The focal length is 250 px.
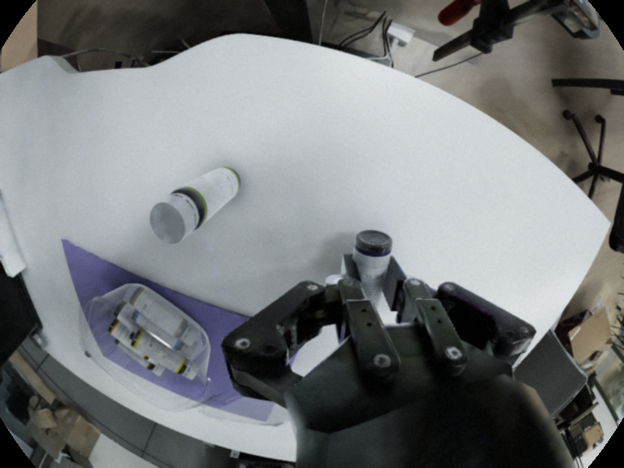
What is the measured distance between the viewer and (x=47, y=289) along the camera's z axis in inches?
10.17

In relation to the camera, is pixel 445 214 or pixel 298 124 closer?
pixel 298 124

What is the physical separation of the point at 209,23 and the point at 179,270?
0.984 metres

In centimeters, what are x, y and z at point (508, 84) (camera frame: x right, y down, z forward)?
(81.3, -62.1, 67.1)

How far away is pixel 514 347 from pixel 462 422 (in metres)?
0.072

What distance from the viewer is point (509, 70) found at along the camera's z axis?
643 mm

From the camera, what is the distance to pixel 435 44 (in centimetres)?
65.4

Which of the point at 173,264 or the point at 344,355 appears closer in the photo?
the point at 344,355

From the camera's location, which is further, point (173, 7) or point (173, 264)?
point (173, 7)

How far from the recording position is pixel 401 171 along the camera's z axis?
0.161m

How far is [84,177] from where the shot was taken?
171 millimetres

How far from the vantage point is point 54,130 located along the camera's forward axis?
148 mm

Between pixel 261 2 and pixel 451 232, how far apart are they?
39.38 inches

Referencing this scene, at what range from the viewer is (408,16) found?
0.616 meters

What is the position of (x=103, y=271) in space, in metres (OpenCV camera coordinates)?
(-0.241, 0.044, 0.216)

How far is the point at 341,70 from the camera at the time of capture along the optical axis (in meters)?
0.135

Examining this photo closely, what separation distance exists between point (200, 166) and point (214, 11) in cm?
96.8
